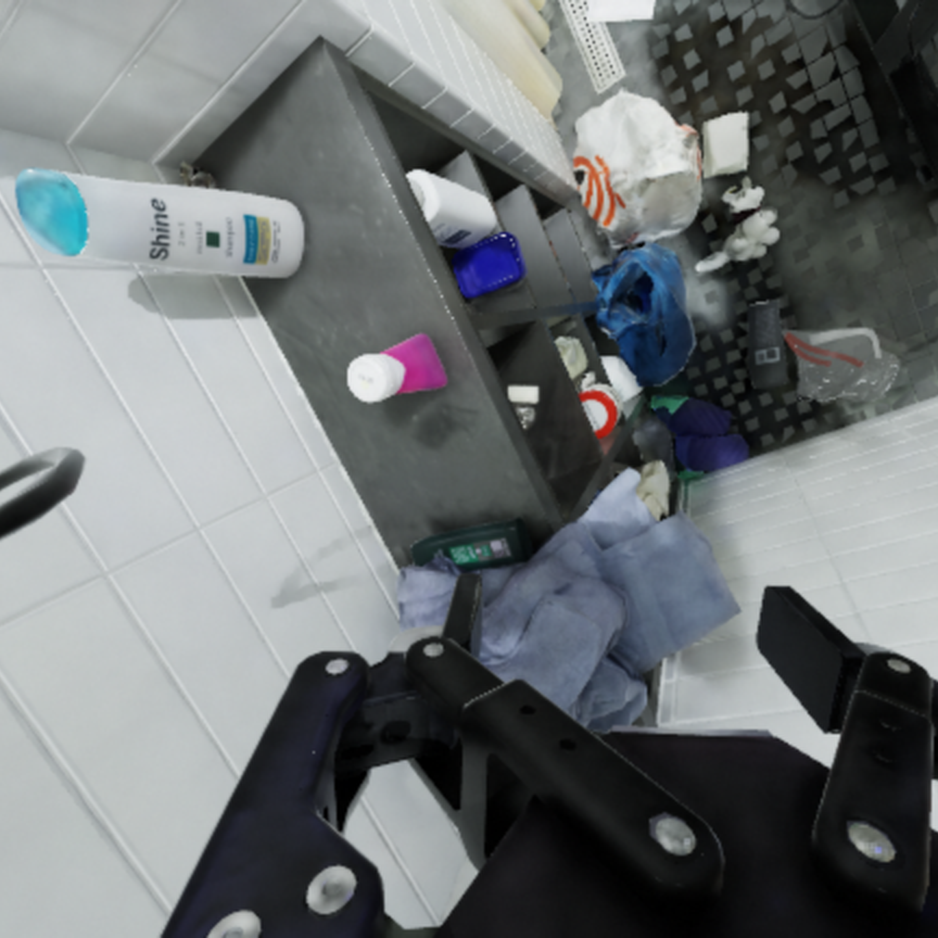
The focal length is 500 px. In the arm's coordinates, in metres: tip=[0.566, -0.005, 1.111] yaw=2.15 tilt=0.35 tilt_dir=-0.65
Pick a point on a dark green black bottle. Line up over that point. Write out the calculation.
Dark green black bottle: at (489, 541)
Going straight down, the gripper lands at: (690, 333)
Error right in the picture ~ -0.157 m
Error up in the picture ~ -0.161 m
Picture right, in the arm's axes = (cos(yaw), sin(yaw)) = (cos(2.15), sin(2.15)) = (-0.547, 0.837)
Picture up, in the arm's axes = (-sin(yaw), cos(yaw)) = (-0.837, -0.547)
Move = error right * picture right + error up * picture up = -0.157 * (-0.547, 0.837) + (-0.161) * (-0.837, -0.547) = (0.221, -0.043) m
Target = tip + move = (0.566, -0.005) + (0.221, -0.043) = (0.787, -0.048) m
Length of the move = sqrt(0.221**2 + (-0.043)**2) = 0.225 m
Lined up before the move (within 0.02 m)? 0.225 >= 0.02, so no
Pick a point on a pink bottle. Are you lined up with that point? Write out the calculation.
Pink bottle: at (389, 368)
Going straight down, the gripper lands at: (690, 333)
Error right in the picture ~ -0.225 m
Error up in the picture ~ 0.020 m (measured in the arm's xy plane; from this camera angle, the point appears below the landing spot)
Picture right, in the arm's axes = (cos(yaw), sin(yaw)) = (cos(2.15), sin(2.15)) = (-0.547, 0.837)
Picture up, in the arm's axes = (-sin(yaw), cos(yaw)) = (-0.837, -0.547)
Move = error right * picture right + error up * picture up = -0.225 * (-0.547, 0.837) + 0.020 * (-0.837, -0.547) = (0.106, -0.199) m
Target = tip + move = (0.566, -0.005) + (0.106, -0.199) = (0.672, -0.204) m
Length of the move = sqrt(0.106**2 + (-0.199)**2) = 0.225 m
Lined up (within 0.02 m)? 0.225 >= 0.02, so no
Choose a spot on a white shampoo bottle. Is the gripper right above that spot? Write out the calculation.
White shampoo bottle: at (122, 231)
Going straight down, the gripper lands at: (690, 333)
Error right in the picture ~ -0.383 m
Error up in the picture ~ 0.113 m
Picture right, in the arm's axes = (cos(yaw), sin(yaw)) = (cos(2.15), sin(2.15)) = (-0.547, 0.837)
Picture up, in the arm's axes = (-sin(yaw), cos(yaw)) = (-0.837, -0.547)
Move = error right * picture right + error up * picture up = -0.383 * (-0.547, 0.837) + 0.113 * (-0.837, -0.547) = (0.115, -0.382) m
Target = tip + move = (0.566, -0.005) + (0.115, -0.382) = (0.681, -0.387) m
Length of the move = sqrt(0.115**2 + (-0.382)**2) = 0.399 m
Lined up (within 0.02 m)? 0.399 >= 0.02, so no
